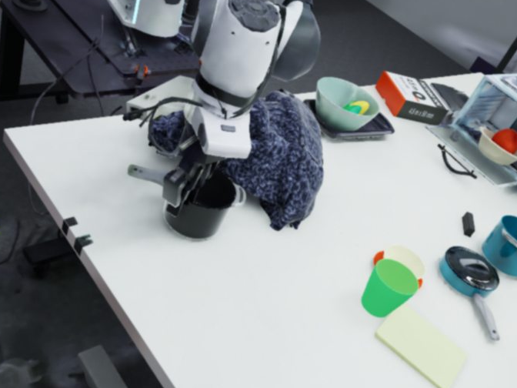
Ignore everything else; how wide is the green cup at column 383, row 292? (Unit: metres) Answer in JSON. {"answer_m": 0.068}
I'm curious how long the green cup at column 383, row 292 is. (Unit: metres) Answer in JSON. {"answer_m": 0.101}
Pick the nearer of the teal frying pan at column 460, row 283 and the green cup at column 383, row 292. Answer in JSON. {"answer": "green cup"}
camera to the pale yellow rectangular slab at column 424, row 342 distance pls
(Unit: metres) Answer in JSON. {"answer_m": 0.952}
